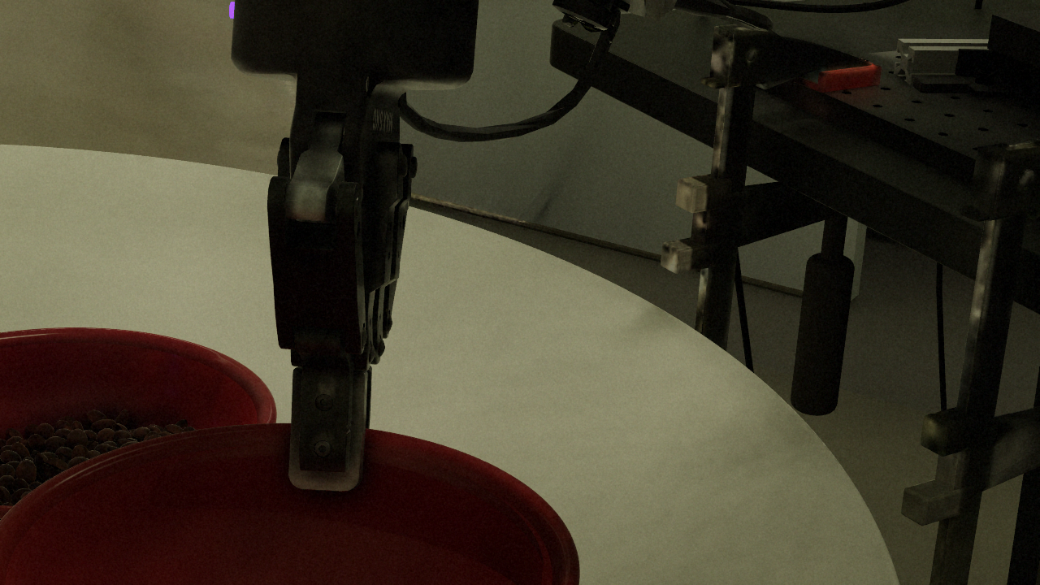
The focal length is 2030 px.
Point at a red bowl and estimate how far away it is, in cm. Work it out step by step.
Position in the image: (444, 517)
Opposite edges: (182, 460), (534, 536)
Size in the image = sqrt((534 - 182)**2 + (536 - 460)**2) = 360 px
Real size ~ 11.3 cm
Depth = focal length * real size / size in the image = 2030 * 11.3 / 360 = 63.7 cm
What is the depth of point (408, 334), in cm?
99.8
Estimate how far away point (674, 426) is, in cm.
92.0
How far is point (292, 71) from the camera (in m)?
0.596
